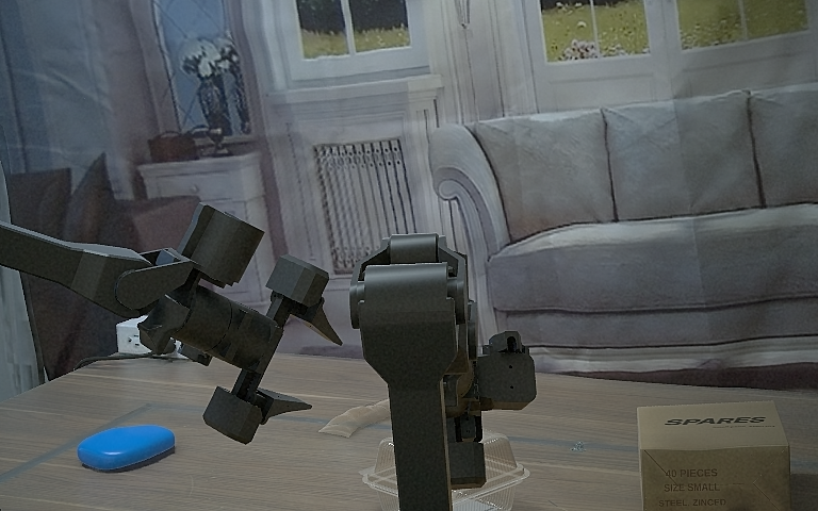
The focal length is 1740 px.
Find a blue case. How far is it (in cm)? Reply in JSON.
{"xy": [133, 443], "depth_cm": 208.0}
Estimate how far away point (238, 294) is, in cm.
256.5
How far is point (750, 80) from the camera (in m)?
2.148
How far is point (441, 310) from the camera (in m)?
1.241
